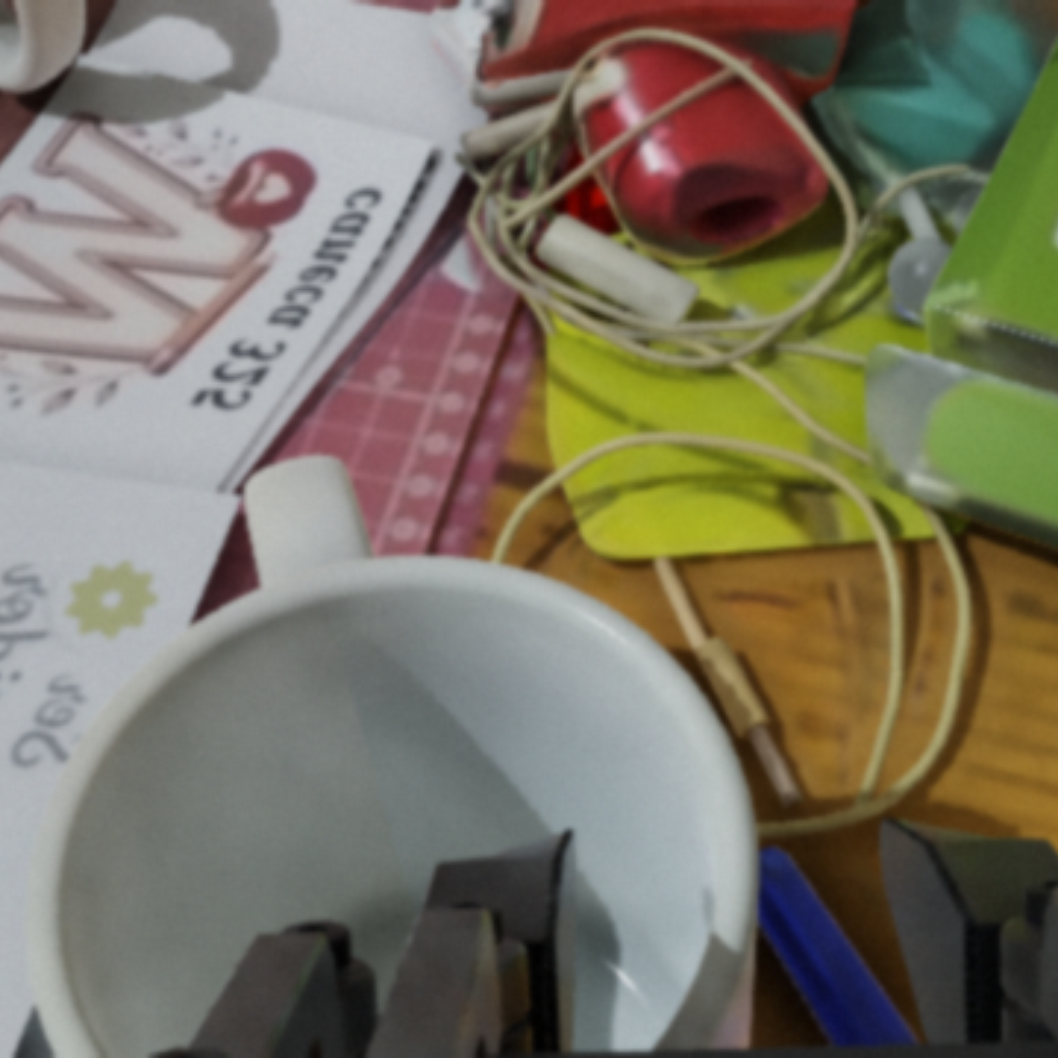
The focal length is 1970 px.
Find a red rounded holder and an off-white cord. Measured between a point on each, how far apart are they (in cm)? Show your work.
Red rounded holder: pixel (692, 177), depth: about 38.0 cm
Off-white cord: pixel (559, 245), depth: about 38.5 cm
Difference in the image plane: about 2.9 cm
Depth difference = 38.5 - 38.0 = 0.5 cm
Straight-line distance = sqrt(difference in the image plane^2 + depth difference^2) = sqrt(2.9^2 + 0.5^2) = 2.9 cm
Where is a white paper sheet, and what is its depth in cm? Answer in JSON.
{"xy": [342, 42], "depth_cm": 42.4}
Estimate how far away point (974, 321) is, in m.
0.347
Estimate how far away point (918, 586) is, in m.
0.358
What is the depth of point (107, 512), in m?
0.357
